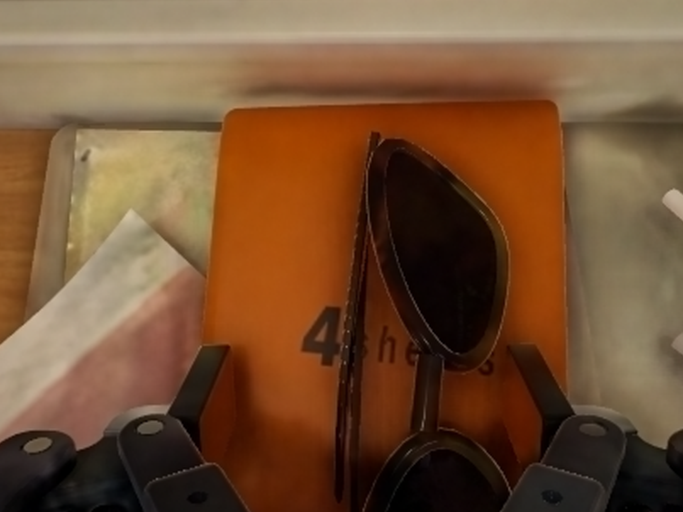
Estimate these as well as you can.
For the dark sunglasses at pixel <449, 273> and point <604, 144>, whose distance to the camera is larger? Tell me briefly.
Point <604, 144> is more distant.
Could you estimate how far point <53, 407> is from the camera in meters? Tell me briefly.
Point <53, 407> sits about 0.188 m away.
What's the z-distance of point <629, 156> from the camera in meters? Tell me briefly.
Roughly 0.219 m.
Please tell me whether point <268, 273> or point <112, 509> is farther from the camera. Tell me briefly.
The more distant is point <268, 273>.
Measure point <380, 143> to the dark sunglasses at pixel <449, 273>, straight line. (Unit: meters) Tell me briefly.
I get 0.041 m.
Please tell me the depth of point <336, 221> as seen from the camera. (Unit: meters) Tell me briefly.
It's roughly 0.198 m from the lens.
